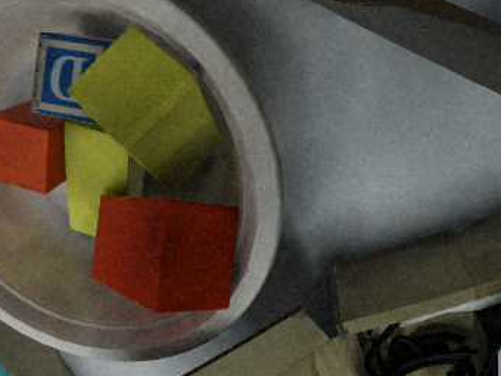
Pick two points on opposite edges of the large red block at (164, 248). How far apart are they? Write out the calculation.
Real span ≈ 3.5 cm
Opposite edges: (158, 312), (169, 199)
Span in pixels = sqrt((169 - 158)^2 + (312 - 199)^2) = 114 px
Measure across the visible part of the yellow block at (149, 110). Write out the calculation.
Real span ≈ 2.9 cm
Opposite edges: (117, 143), (190, 70)
Span in pixels = sqrt((190 - 117)^2 + (143 - 70)^2) = 103 px
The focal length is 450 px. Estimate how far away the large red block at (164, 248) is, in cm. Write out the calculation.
Depth = focal length * real span / span in pixels = 450 * 3.5 / 114 = 13.8 cm
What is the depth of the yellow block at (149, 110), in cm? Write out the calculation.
Depth = focal length * real span / span in pixels = 450 * 2.9 / 103 = 12.7 cm
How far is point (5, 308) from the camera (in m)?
0.16
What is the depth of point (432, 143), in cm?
19.1
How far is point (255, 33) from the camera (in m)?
0.17
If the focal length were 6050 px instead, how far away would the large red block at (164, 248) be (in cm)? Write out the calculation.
Depth = focal length * real span / span in pixels = 6050 * 3.5 / 114 = 185.7 cm
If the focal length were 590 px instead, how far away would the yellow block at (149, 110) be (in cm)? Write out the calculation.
Depth = focal length * real span / span in pixels = 590 * 2.9 / 103 = 16.6 cm
